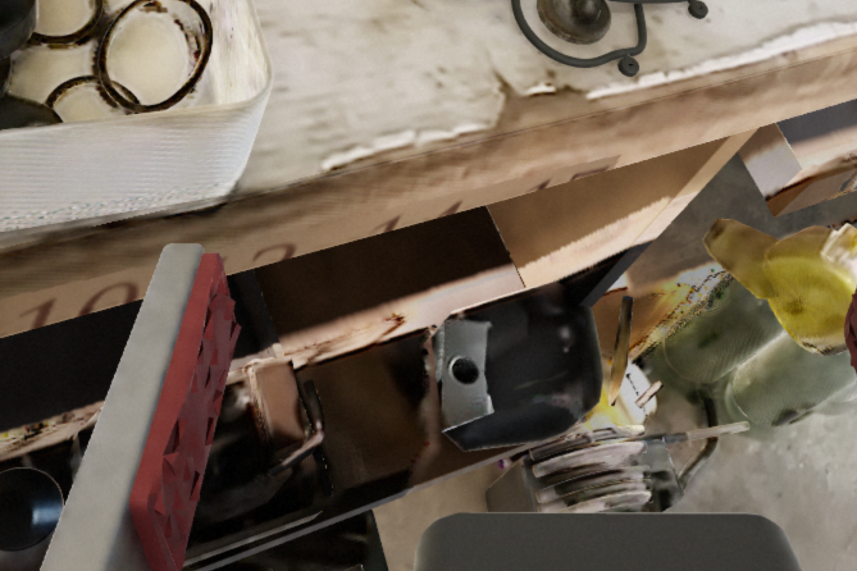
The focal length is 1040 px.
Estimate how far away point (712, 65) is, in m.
0.301
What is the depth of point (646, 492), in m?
1.040
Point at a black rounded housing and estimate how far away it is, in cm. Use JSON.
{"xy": [552, 368], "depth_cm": 64.7}
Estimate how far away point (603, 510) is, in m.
1.027
